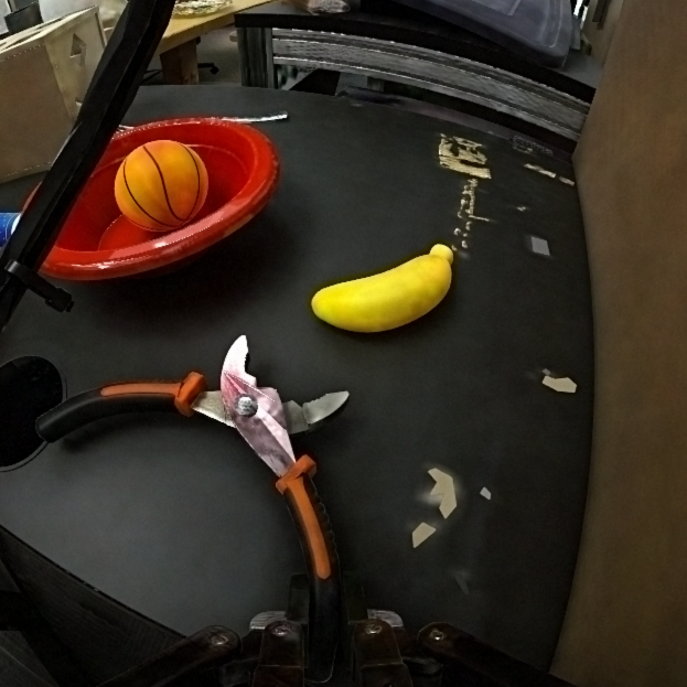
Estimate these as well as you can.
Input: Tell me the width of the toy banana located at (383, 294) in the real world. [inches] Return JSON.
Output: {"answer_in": 1.2}
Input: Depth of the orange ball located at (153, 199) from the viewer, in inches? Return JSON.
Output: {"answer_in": 8.7}
